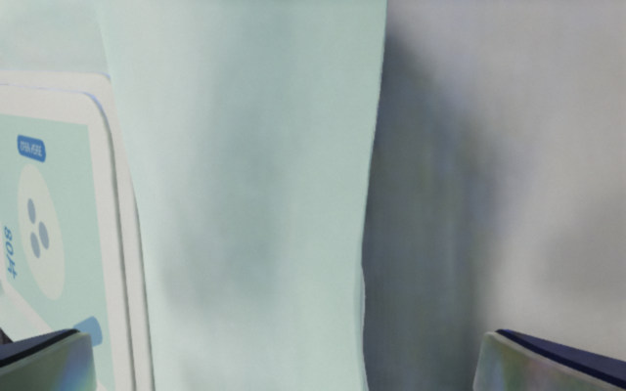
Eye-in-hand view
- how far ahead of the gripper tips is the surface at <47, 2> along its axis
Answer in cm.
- ~1.9cm
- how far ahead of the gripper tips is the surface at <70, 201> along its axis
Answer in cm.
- ~3.9cm
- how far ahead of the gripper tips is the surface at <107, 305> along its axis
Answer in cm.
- ~2.8cm
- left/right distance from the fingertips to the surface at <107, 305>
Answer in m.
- Left 0.039m
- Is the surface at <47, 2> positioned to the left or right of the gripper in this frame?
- Left
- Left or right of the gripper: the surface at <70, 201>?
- Left
